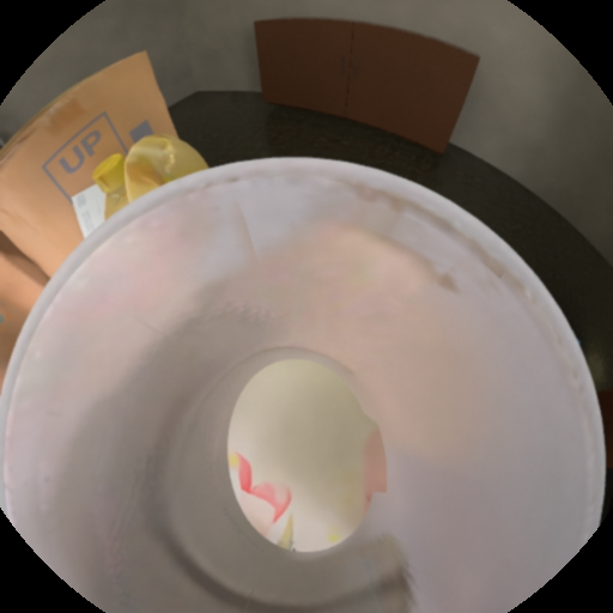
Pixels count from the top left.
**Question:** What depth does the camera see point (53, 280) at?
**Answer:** about 2.2 centimeters

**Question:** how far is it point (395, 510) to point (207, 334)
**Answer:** about 10.4 centimeters

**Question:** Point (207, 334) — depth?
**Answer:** about 6.6 centimeters

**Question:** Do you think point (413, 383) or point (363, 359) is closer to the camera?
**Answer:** point (413, 383)

